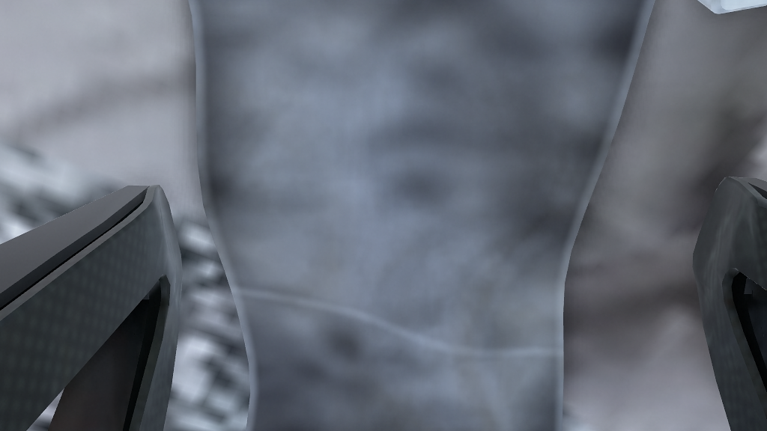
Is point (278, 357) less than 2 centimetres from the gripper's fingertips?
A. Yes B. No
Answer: B
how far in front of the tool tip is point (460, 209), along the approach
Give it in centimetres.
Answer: 0.8 centimetres.
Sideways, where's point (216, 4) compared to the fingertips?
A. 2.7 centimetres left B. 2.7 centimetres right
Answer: A
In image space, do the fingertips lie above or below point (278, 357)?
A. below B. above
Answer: B
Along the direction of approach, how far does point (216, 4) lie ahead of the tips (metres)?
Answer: 0.010 metres.
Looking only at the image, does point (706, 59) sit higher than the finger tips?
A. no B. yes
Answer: B
